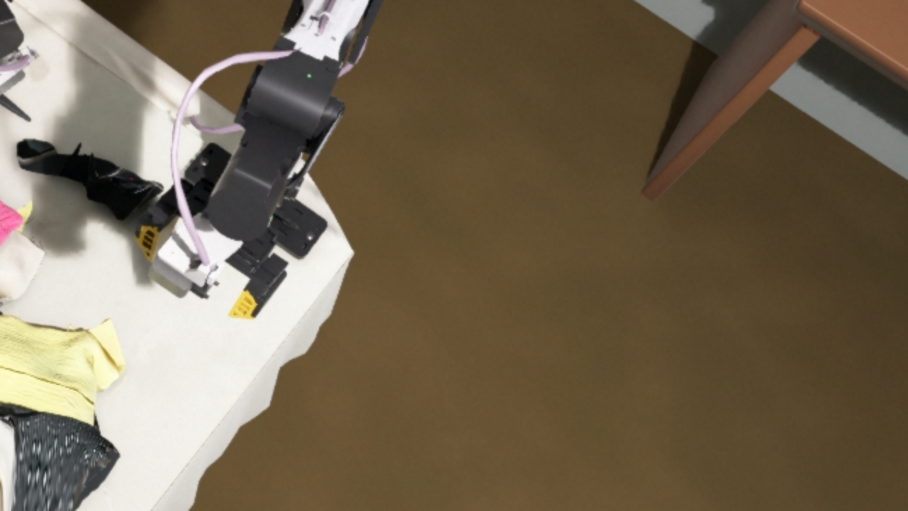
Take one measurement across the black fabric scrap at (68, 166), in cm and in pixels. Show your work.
Actual size: about 18.9 cm
Edges: (18, 141), (144, 204)
Size in pixels = sqrt((144 - 18)^2 + (204 - 141)^2) = 141 px
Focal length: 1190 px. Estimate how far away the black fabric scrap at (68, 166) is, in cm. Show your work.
Distance = focal length * actual size / size in pixels = 1190 * 18.9 / 141 = 159.5 cm
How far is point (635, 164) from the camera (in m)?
2.78
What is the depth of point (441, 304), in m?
2.45
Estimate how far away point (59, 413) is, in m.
1.32
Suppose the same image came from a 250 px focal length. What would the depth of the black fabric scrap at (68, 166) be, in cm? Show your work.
Distance = focal length * actual size / size in pixels = 250 * 18.9 / 141 = 33.5 cm
